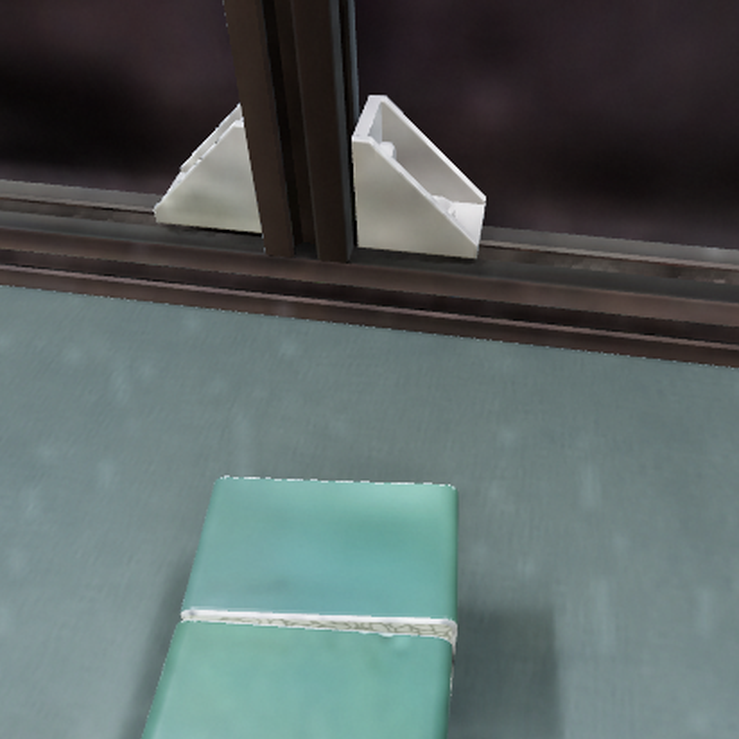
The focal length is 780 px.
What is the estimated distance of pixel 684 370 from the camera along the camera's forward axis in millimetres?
177

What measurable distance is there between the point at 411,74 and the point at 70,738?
0.467 ft

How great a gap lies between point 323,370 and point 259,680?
9.4cm

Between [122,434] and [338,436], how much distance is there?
47 mm

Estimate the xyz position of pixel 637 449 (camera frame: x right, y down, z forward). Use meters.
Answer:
(0.057, 0.017, 0.162)

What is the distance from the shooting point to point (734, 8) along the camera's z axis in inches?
5.71

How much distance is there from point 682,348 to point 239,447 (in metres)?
0.10

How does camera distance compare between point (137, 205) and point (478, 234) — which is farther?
point (137, 205)

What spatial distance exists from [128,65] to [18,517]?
0.337 feet

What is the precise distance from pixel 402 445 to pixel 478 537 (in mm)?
27

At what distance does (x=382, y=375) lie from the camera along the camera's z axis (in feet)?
0.59

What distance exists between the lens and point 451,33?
160 millimetres

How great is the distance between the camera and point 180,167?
0.20 m

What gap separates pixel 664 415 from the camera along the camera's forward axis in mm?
168

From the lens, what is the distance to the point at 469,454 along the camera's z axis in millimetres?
163

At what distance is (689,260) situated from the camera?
17.5 cm

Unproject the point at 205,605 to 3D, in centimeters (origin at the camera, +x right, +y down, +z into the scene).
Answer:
(-2.1, 3.1, 10.2)

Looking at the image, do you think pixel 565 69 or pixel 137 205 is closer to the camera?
pixel 565 69

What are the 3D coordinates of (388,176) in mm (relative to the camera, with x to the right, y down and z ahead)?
(4, -41, 164)

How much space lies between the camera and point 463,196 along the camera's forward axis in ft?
0.60
